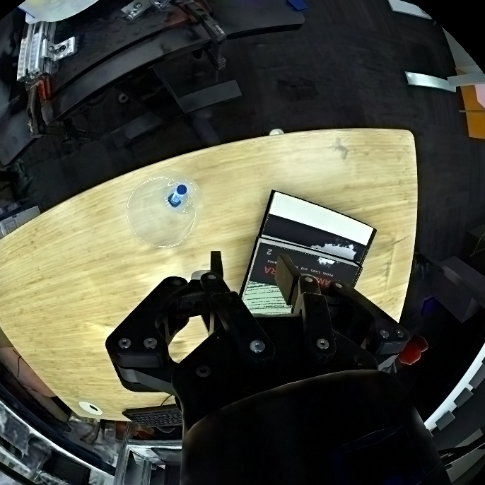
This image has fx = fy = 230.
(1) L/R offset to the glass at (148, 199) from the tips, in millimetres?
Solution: Should be 112 millimetres to the left.
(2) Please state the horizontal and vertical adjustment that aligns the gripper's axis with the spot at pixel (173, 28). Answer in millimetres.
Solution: You'd move 83 millimetres to the left and 295 millimetres up.
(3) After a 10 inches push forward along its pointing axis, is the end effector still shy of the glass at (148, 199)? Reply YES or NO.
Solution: NO
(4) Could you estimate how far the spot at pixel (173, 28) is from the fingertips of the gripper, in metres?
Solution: Around 0.355 metres to the spot at pixel (173, 28).
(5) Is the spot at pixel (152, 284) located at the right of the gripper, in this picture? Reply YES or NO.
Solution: NO
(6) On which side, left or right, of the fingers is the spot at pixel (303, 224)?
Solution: Going by the photo, right.
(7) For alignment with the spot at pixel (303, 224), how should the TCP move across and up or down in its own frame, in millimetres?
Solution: The alignment correction needed for the spot at pixel (303, 224) in the gripper's own frame is 119 millimetres to the right and 20 millimetres down.
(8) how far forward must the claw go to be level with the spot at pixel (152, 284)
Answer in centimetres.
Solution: Still 20.7 centimetres.
